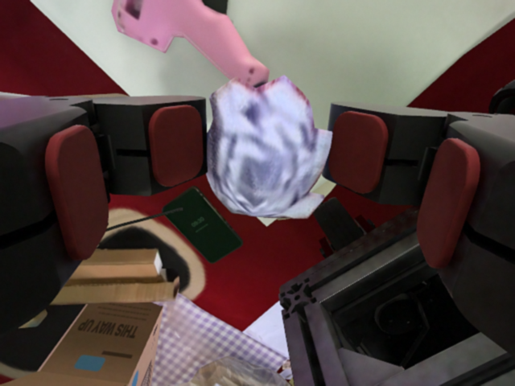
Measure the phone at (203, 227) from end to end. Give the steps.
Real span ~ 14.5 cm
Edges: (177, 196), (226, 254)
Apparent span = sqrt((226 - 177)**2 + (254 - 196)**2) = 76 px
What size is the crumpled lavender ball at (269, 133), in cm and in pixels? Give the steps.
Real span ~ 6.7 cm
Edges: (265, 217), (272, 80)
Apparent span = sqrt((272 - 265)**2 + (217 - 80)**2) = 137 px
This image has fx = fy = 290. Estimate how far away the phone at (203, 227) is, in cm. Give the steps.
Depth = focal length * real span / apparent span = 290 * 14.5 / 76 = 55.3 cm
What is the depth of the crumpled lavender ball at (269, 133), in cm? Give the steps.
Depth = focal length * real span / apparent span = 290 * 6.7 / 137 = 14.2 cm
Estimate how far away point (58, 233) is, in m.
0.068
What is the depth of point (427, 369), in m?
0.171
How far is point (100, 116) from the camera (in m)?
0.111
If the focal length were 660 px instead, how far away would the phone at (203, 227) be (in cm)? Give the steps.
Depth = focal length * real span / apparent span = 660 * 14.5 / 76 = 125.9 cm
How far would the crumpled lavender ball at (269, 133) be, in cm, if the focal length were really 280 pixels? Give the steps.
Depth = focal length * real span / apparent span = 280 * 6.7 / 137 = 13.7 cm
